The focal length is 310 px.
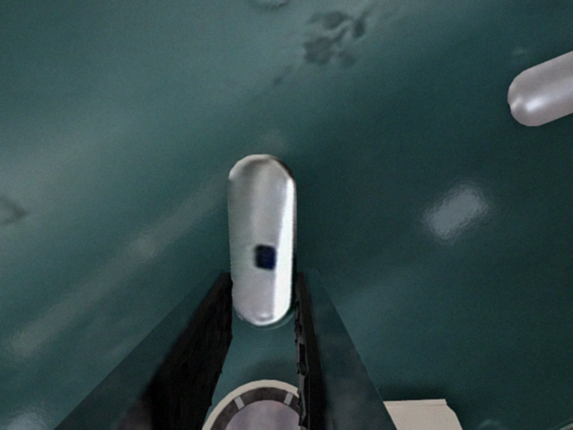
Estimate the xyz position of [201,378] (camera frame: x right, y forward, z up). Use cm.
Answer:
(-1.7, 6.2, -3.2)

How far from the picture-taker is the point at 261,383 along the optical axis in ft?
0.363

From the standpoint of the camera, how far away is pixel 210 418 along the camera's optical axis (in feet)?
0.333

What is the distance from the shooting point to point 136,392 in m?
0.041

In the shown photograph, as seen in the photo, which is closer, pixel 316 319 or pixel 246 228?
pixel 316 319

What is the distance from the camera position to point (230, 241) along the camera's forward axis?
93 millimetres

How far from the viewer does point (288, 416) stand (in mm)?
103

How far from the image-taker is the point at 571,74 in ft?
0.348

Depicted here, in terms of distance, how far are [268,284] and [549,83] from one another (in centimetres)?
11.5

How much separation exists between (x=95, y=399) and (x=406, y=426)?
0.112 m

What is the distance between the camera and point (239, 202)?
0.089m

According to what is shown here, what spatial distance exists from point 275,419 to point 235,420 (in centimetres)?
1.3

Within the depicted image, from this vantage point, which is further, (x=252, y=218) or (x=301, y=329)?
(x=252, y=218)

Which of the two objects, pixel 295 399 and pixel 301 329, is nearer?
pixel 301 329

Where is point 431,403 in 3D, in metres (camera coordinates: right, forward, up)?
(0.054, 0.117, -0.070)

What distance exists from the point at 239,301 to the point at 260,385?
0.037 metres

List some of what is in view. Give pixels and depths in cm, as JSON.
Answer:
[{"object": "oval cover", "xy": [261, 245], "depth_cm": 9.0}]

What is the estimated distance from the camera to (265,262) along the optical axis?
0.091 m
